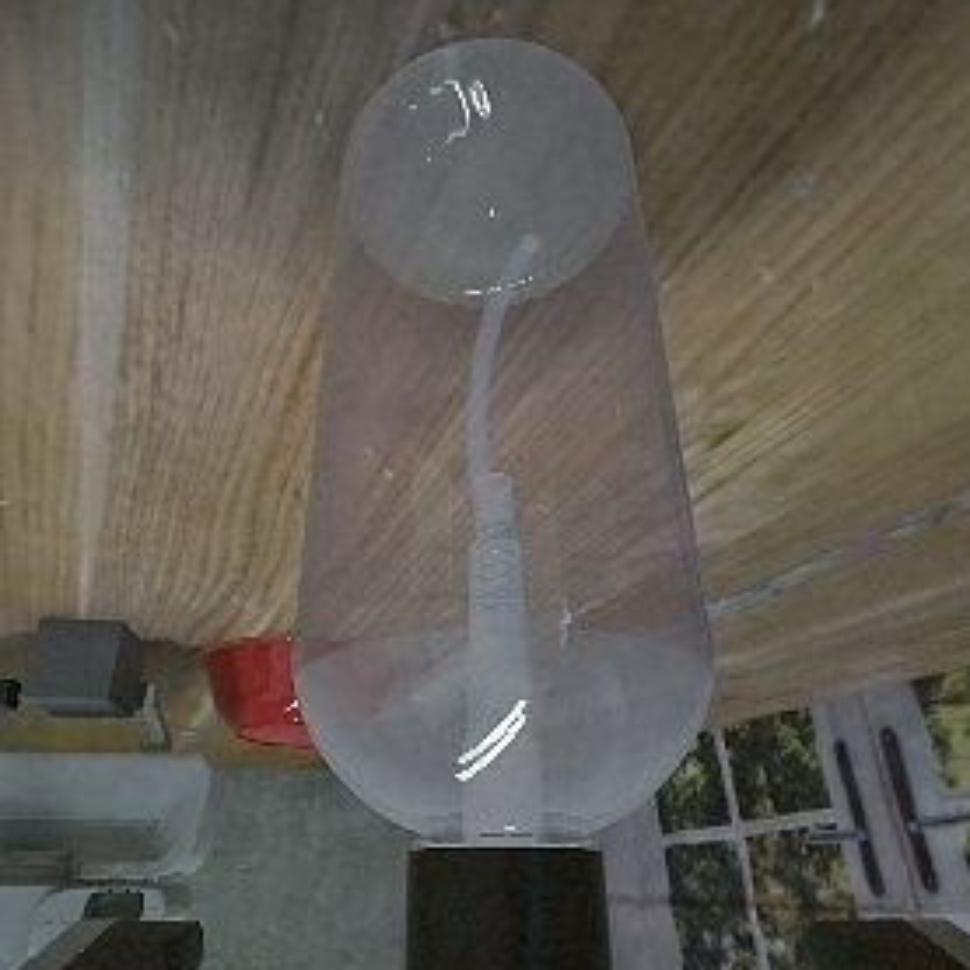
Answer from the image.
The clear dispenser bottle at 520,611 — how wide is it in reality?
Around 2.3 in, I'd say.
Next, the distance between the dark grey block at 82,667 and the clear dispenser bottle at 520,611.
17.0 in
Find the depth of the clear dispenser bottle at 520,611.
Approximately 3.4 in.
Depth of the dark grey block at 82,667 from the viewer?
Estimated at 17.2 in.
